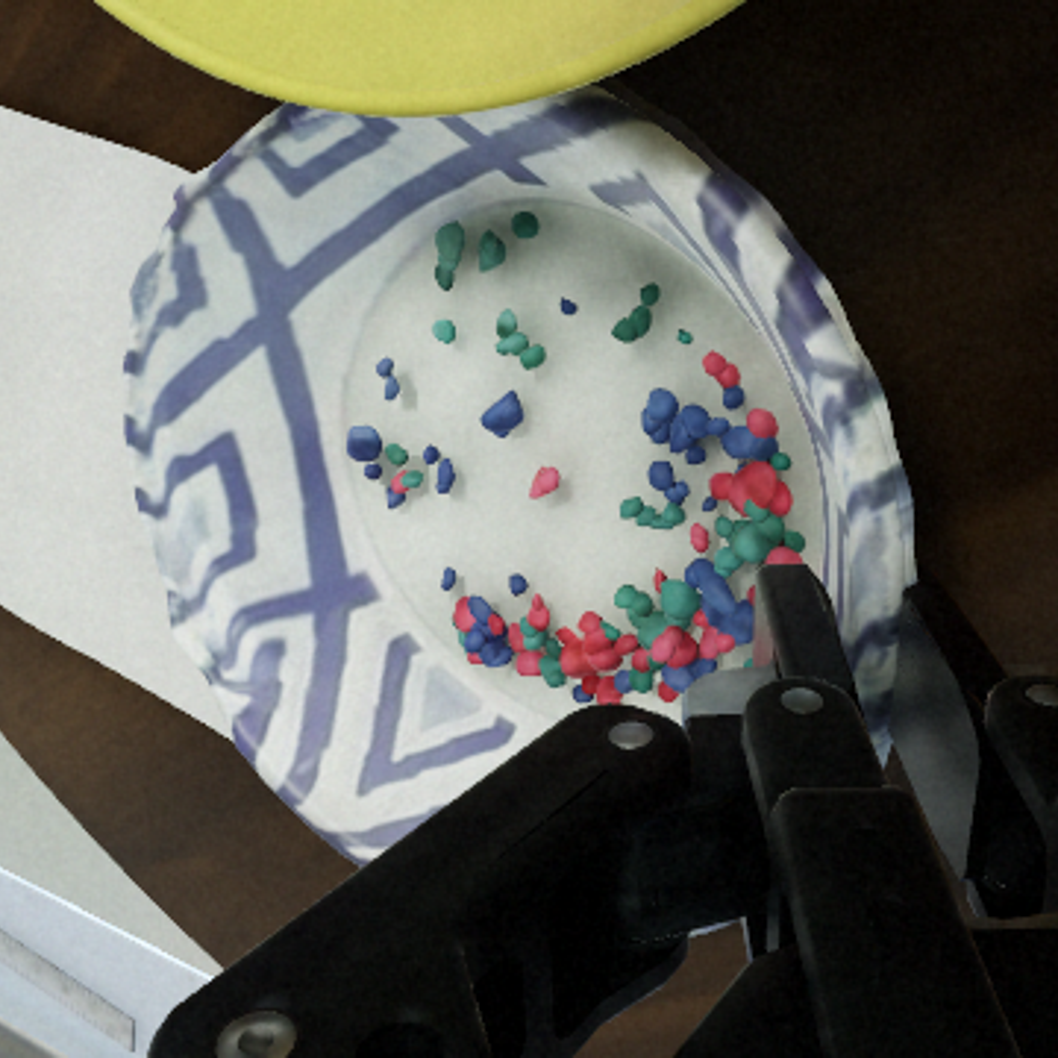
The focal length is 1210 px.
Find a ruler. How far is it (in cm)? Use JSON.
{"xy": [42, 977], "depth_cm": 76.9}
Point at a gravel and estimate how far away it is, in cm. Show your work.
Pixel: (480, 615)
Edge pixels: (470, 595), (494, 666)
Size in the image = sqrt((494 - 470)^2 + (666 - 595)^2) = 75 px
Physical size ≈ 1.5 cm
Distance = focal length * physical size / size in the image = 1210 * 1.5 / 75 = 24.2 cm
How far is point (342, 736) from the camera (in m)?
0.241
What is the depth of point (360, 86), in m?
0.148
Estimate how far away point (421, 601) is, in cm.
25.2
